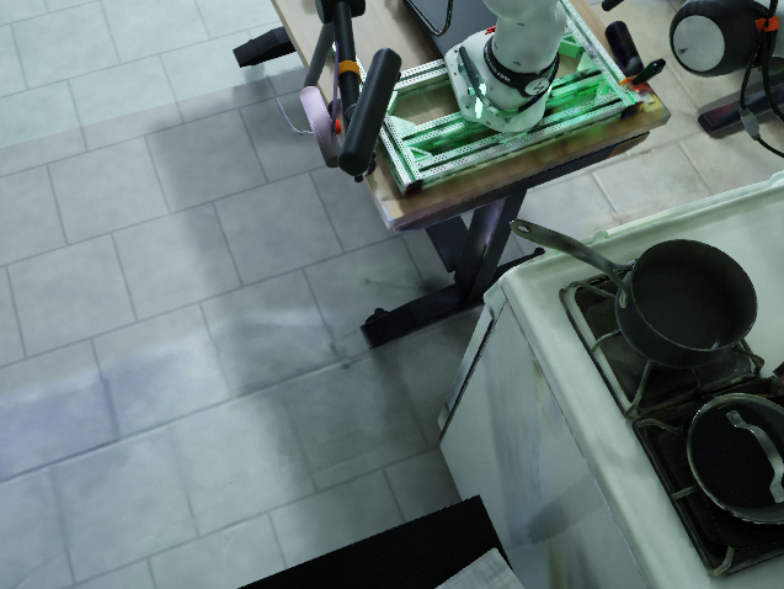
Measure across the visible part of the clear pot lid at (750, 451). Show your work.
True size: about 16.8 cm
Endpoints: (750, 394), (750, 522)
Apparent size = 522 - 394 = 128 px
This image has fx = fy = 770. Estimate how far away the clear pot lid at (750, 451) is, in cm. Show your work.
Distance from the camera = focal length * true size / apparent size = 770 * 16.8 / 128 = 101.1 cm
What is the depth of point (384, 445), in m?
1.972
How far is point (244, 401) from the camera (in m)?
2.022
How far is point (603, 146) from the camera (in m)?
1.511
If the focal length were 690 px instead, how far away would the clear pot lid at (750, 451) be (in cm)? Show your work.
Distance from the camera = focal length * true size / apparent size = 690 * 16.8 / 128 = 90.6 cm
